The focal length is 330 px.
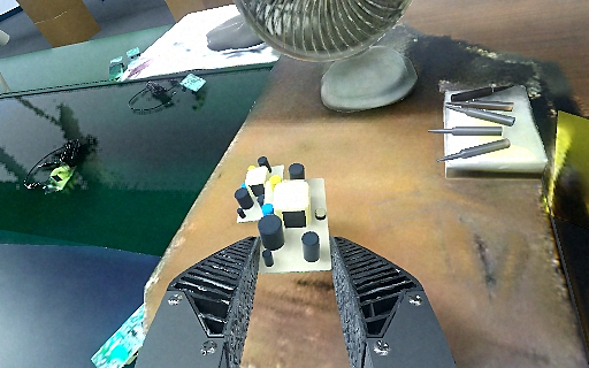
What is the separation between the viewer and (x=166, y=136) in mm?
570

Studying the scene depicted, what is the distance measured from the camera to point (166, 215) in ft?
1.390

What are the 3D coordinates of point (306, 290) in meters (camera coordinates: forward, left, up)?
(0.200, -0.007, -0.065)

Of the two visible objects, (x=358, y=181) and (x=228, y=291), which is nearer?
(x=228, y=291)

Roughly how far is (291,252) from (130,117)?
62.8cm

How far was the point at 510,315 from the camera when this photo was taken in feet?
0.529

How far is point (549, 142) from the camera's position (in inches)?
8.71

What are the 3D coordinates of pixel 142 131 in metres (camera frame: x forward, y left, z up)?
(0.607, 0.284, 0.097)

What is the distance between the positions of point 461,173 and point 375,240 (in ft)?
0.249

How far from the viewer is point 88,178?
542 millimetres

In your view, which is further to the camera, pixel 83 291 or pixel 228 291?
pixel 83 291

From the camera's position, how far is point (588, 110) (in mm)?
237

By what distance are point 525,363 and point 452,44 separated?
314mm

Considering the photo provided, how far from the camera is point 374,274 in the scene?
126 mm

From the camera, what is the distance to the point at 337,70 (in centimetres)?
32.3

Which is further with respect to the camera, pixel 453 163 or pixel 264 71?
pixel 264 71

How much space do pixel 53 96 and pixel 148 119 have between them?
1.571 ft
